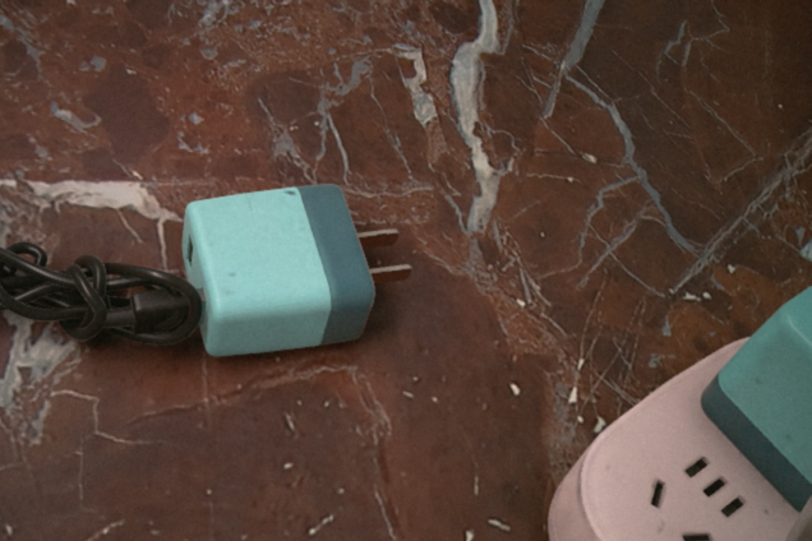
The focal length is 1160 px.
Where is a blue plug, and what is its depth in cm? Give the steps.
Location: (273, 285)
Endpoints: (288, 187), (308, 346)
Size in the image = sqrt((308 - 288)^2 + (346 - 187)^2) = 160 px
True size: about 4.5 cm
Distance from the camera = focal length * true size / size in the image = 1160 * 4.5 / 160 = 32.6 cm
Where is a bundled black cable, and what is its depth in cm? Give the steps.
Location: (96, 300)
Endpoints: (63, 330), (78, 256)
Size in the image = sqrt((78 - 63)^2 + (330 - 256)^2) = 76 px
True size: about 2.0 cm
Distance from the camera = focal length * true size / size in the image = 1160 * 2.0 / 76 = 30.5 cm
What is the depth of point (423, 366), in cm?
33.2
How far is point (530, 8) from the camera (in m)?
0.42
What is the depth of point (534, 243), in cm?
36.4
